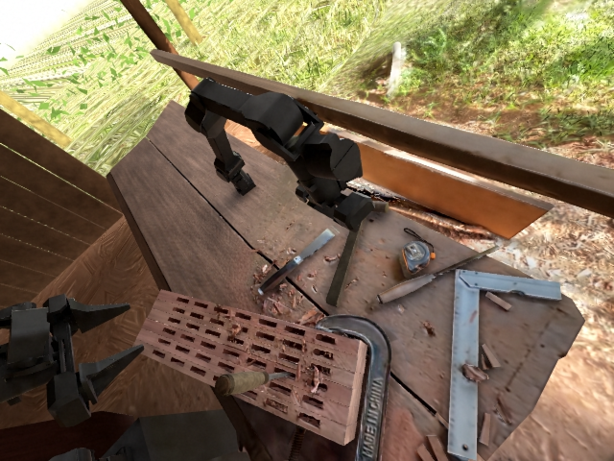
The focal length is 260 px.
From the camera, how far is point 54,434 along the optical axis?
1.077m

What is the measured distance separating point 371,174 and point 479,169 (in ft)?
3.024

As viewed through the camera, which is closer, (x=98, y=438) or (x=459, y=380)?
(x=459, y=380)

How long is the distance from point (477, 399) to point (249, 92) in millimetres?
1254

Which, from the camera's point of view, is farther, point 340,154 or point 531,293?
point 531,293

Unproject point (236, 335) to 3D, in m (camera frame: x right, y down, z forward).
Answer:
(-0.153, 0.227, 0.562)

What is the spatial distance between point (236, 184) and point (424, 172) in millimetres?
787

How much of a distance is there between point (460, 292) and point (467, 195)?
2.394ft

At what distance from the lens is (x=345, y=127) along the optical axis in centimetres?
80.6

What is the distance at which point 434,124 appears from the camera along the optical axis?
1.995ft

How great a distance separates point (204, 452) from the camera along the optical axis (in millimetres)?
701

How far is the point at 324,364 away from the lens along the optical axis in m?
0.468

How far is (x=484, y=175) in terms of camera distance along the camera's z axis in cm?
55.2

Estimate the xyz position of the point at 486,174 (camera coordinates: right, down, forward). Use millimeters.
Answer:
(377, -118, 544)

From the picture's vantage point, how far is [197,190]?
1064 mm

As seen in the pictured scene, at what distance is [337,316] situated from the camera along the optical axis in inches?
21.07

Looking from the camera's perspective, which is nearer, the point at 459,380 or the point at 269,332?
the point at 459,380

